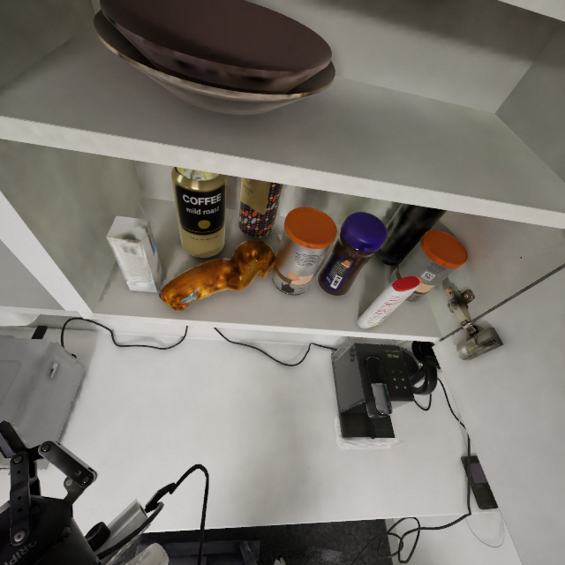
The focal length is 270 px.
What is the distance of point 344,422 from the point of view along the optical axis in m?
0.995

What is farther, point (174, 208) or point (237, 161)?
point (174, 208)

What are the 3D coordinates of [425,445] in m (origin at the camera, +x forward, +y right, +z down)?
(1.026, 0.537, 0.613)

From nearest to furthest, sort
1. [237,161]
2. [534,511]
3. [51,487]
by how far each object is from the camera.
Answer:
[237,161], [534,511], [51,487]

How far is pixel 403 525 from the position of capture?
1.450 metres

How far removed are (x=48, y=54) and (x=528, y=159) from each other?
0.536 metres

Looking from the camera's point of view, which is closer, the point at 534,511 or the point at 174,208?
the point at 534,511

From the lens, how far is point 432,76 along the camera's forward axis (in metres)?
0.381

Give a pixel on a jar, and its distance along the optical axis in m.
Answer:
(199, 213), 0.395 m

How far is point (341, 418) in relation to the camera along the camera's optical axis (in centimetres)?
100.1

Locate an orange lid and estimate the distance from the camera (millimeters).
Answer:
[298, 221], 386 millimeters

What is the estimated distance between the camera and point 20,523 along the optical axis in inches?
8.81

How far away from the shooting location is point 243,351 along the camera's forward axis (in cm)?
109.6

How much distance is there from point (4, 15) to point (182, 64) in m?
0.149

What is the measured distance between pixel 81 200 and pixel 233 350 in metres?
0.846

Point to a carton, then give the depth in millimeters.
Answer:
(135, 244), 336 millimeters

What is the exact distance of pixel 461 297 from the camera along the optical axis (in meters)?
0.444

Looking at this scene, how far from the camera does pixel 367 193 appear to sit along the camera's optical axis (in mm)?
251

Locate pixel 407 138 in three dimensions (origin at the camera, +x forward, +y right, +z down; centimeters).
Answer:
(30.5, 14.0, -16.2)

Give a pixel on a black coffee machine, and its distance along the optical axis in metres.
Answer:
[370, 384], 0.868 metres

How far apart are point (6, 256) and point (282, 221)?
17.90 inches
